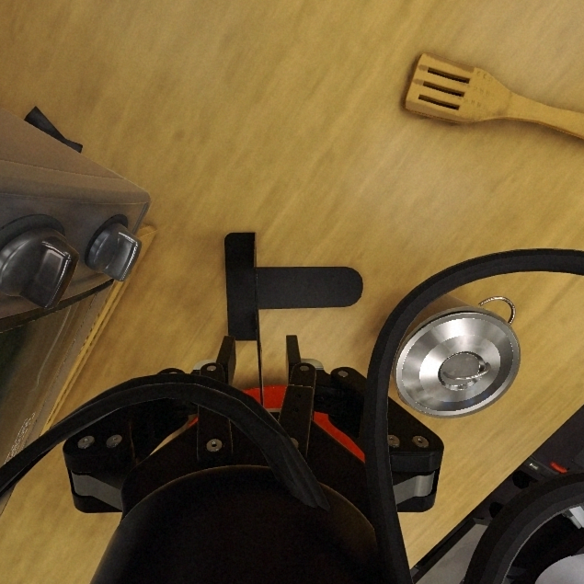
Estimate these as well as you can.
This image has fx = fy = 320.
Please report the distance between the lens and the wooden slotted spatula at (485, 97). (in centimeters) About 28.9 cm.
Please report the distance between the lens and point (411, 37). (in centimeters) About 28.1 cm.
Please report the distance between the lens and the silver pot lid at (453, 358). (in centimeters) About 31.5 cm.
